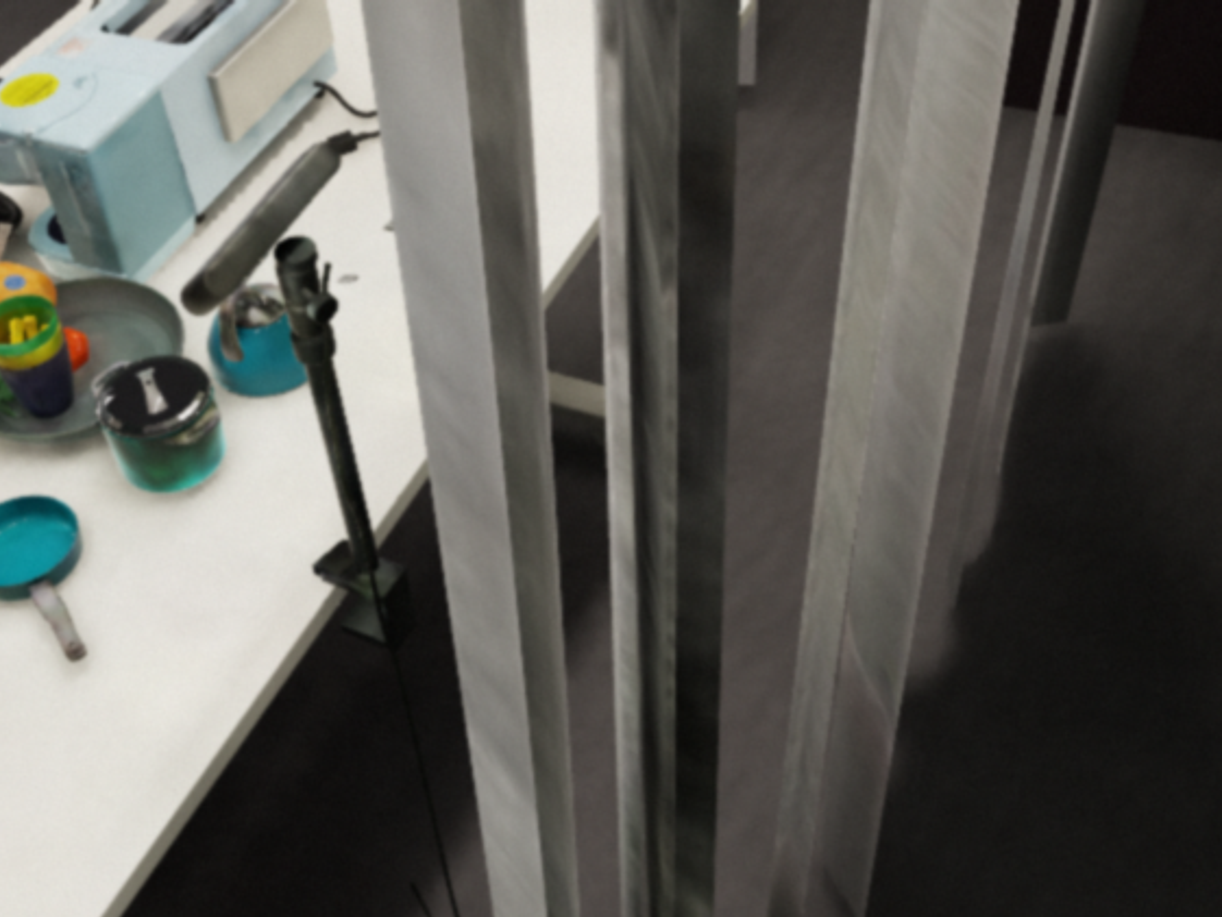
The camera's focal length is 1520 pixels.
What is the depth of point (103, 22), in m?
1.742
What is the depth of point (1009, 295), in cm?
178.6
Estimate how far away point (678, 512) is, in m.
0.794
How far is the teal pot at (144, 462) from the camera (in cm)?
145.2
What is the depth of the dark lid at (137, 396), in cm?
149.3
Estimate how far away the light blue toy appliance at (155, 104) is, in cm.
168.0
